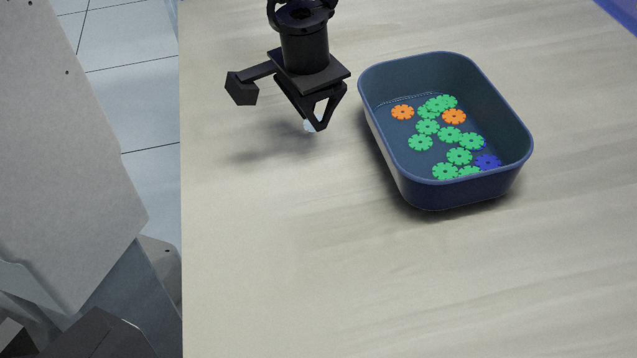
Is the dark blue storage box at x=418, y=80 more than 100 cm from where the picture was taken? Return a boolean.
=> False
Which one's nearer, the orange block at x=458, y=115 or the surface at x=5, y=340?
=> The surface at x=5, y=340, it seems.
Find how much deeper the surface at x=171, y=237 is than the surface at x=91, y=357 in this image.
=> Roughly 145.1 cm farther from the camera.
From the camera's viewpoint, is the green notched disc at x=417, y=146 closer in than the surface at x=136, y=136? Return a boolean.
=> True
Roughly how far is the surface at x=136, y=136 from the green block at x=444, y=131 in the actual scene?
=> ~151.7 cm
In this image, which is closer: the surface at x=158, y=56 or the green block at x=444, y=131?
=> The green block at x=444, y=131, I think.
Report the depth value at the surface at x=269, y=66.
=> Around 61.9 cm.
